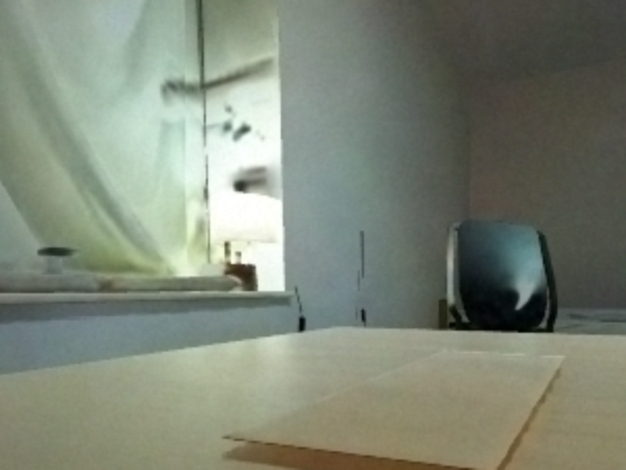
Is it the case that the spot at pixel x=306, y=392 lies farther from the camera than the flat beige rectangle @ x=410, y=400? Format: JSON
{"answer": true}
What's the distance from my viewpoint to the spot at pixel x=252, y=392 in centimetres? Format: JSON
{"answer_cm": 9.5}
depth from camera for the spot at pixel x=558, y=448
I need it in centimetres. Format: JSON
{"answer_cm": 5.2}
distance camera the spot at pixel x=57, y=312
I need it in centimetres. Format: JSON
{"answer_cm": 108.1}
